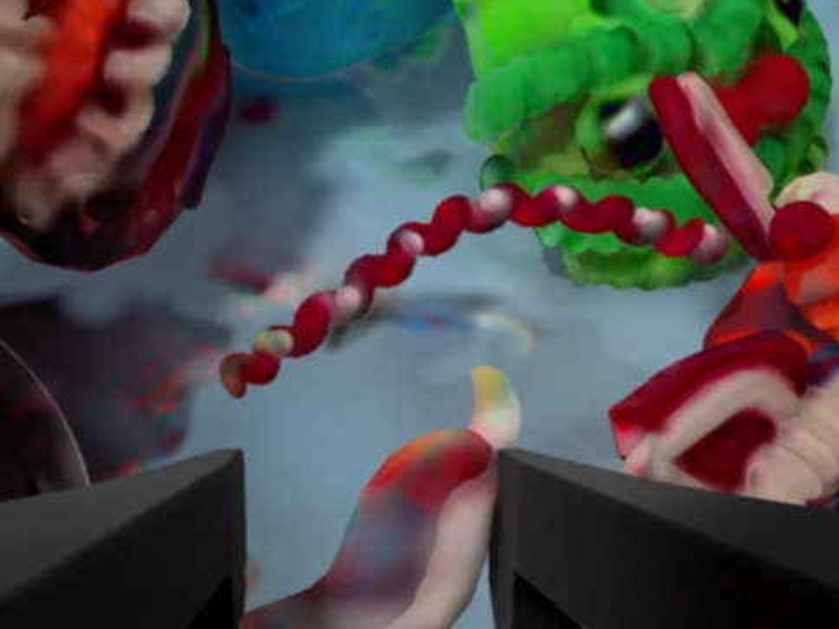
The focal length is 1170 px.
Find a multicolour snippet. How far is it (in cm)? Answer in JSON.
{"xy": [390, 607], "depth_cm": 10.7}
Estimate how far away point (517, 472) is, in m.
0.10
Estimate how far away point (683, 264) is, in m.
0.25
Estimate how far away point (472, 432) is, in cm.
11.0
